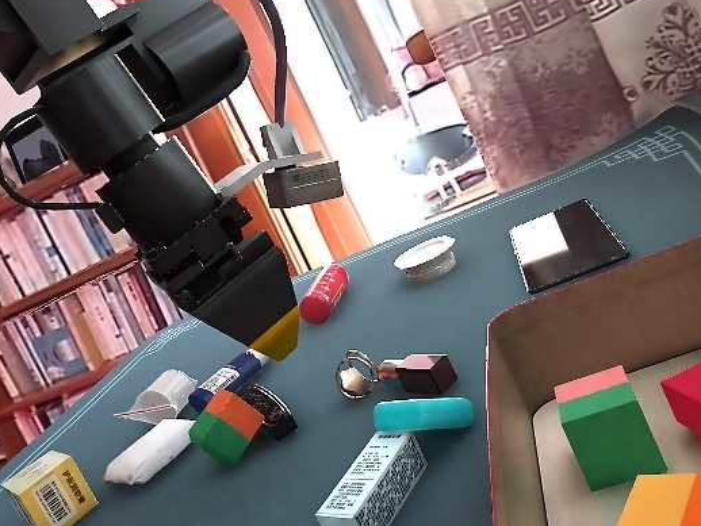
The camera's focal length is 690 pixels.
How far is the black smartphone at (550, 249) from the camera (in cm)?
57.6
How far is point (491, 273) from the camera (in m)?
0.626
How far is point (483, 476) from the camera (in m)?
0.359
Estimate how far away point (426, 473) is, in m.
0.384
